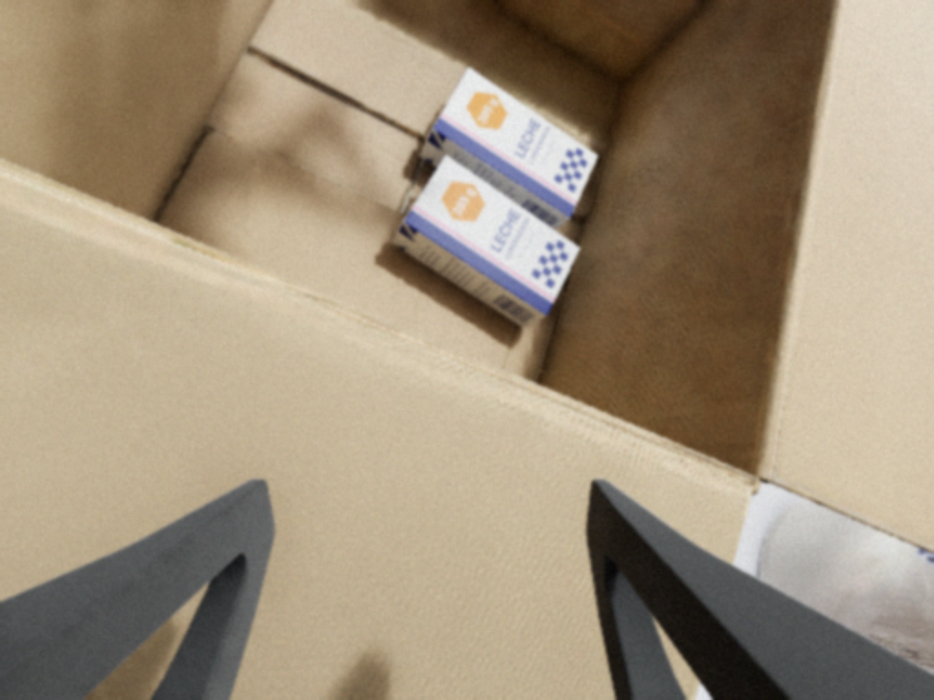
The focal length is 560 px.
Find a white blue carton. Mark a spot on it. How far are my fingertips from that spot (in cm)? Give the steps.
Where the fingertips would meet: pixel (429, 504), depth ≈ 11.6 cm
White blue carton: pixel (456, 212), depth ≈ 38.1 cm
Forward = object depth - fingertip depth = 38.1 - 11.6 = 26.5 cm
Right of the fingertips ≈ 0.1 cm
Down from the fingertips ≈ -12.5 cm
Total distance = sqrt(forward^2 + right^2 + down^2) = sqrt(26.5^2 + 0.1^2 + (-12.5)^2) = 29.3 cm
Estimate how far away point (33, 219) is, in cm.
14.1
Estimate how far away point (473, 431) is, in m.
0.172
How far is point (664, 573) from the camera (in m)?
0.074
